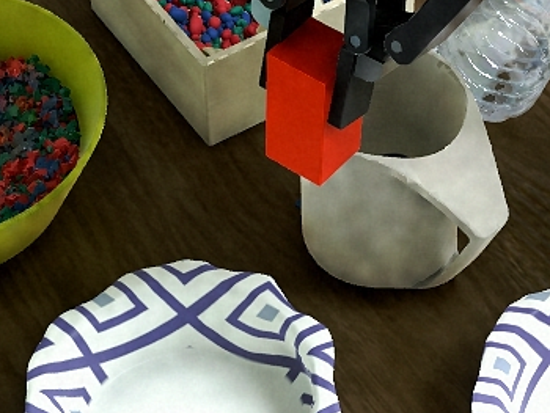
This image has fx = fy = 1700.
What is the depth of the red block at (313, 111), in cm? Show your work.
Real size ≈ 7.0 cm
Opposite edges: (313, 17), (313, 183)
Apparent size = 183 − 17 = 166 px
Distance = focal length × real size ÷ apparent size = 1700 × 7.0 ÷ 166 = 71.7 cm
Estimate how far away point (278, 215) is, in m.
0.879
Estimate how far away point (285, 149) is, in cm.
71.1
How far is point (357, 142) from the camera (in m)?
0.719
